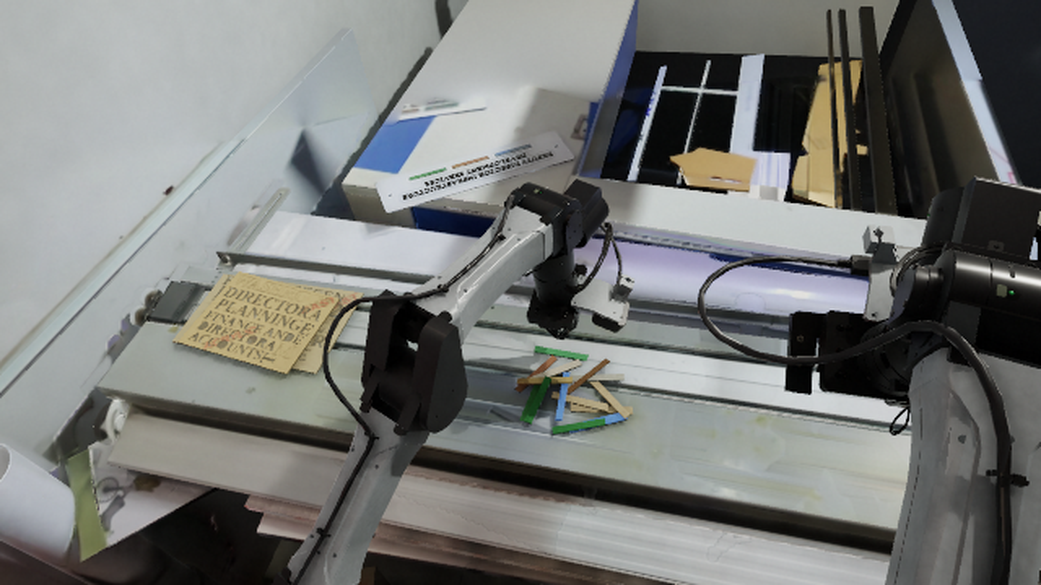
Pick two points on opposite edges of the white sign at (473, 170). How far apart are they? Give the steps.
Real size ≈ 42.8 cm
Opposite edges: (380, 198), (565, 144)
Size in pixels = √((565 - 380)² + (198 - 144)²) = 193 px
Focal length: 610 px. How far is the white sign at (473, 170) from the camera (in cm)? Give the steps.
Depth = focal length · real size / size in pixels = 610 · 42.8 / 193 = 135.3 cm
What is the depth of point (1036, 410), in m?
0.286
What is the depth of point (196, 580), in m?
1.295
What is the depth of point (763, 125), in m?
1.855
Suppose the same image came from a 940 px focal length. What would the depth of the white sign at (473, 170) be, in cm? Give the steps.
Depth = focal length · real size / size in pixels = 940 · 42.8 / 193 = 208.5 cm
